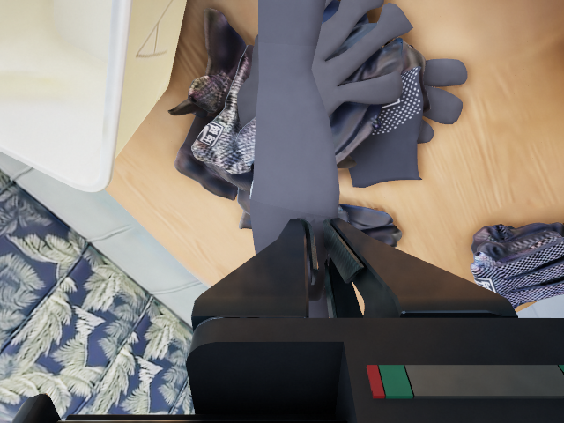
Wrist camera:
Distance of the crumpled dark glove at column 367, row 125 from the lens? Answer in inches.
14.0 inches
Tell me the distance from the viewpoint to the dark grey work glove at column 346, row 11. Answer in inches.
12.0 inches
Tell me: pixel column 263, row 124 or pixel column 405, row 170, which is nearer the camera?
pixel column 263, row 124
